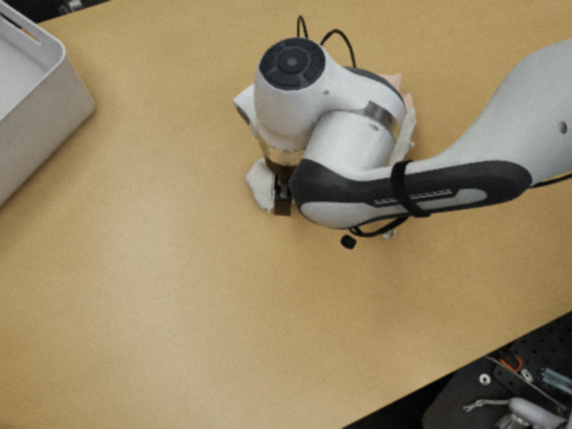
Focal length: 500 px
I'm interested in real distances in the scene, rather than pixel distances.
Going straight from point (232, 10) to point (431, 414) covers 86.5 cm.
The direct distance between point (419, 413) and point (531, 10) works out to 130.6 cm.
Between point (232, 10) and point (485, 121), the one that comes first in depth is point (485, 121).
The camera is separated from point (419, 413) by 170.0 cm.
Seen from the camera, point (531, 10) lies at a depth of 103.0 cm.
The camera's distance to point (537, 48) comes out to 100.0 cm.
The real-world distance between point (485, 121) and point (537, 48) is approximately 71.8 cm.
